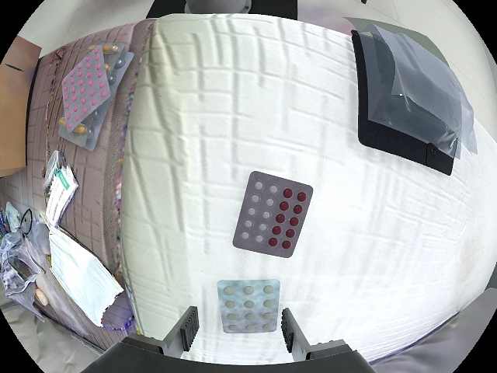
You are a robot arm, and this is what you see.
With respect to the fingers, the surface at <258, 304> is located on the right.
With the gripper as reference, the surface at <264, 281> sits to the right.
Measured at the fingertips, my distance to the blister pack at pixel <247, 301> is 2.0 cm.
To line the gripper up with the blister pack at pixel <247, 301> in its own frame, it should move 0.7 cm right and 1.3 cm up.
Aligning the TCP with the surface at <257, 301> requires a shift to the right.
